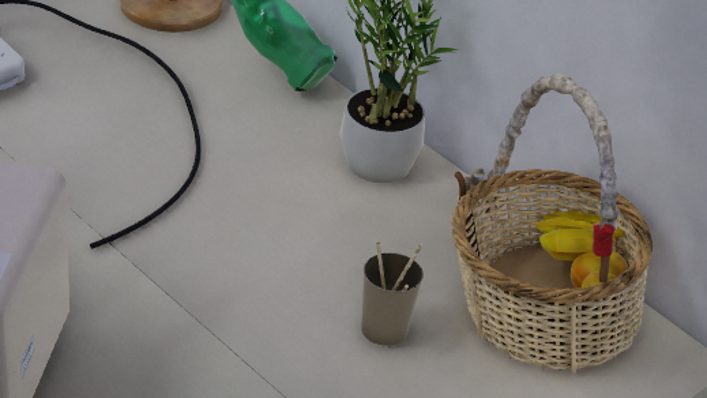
Measure how far the green potted plant @ <375, 135> and the green bottle @ <299, 64> are from each other. [metres]
=> 0.17 meters
Is the yellow bananas @ <571, 228> located more distant from the camera compared to the wooden mug tree stand @ <154, 6>?
=> no
Camera-to-wicker basket @ <507, 314> range, in metres?
=> 1.36 meters
Work out how much farther the green bottle @ <299, 64> lies from the camera than the spot at pixel <574, 225> does. [metres]
=> 0.24 meters
Estimate how far from the lens the green potted plant @ <375, 135> is. [metres]
=> 1.55 meters
need distance the spot at pixel <704, 270> to the yellow bananas @ <571, 228>
[metres]
=> 0.13 meters
Could you estimate how far the spot at pixel <484, 233> is from the camera, in metres?
=> 1.45 meters
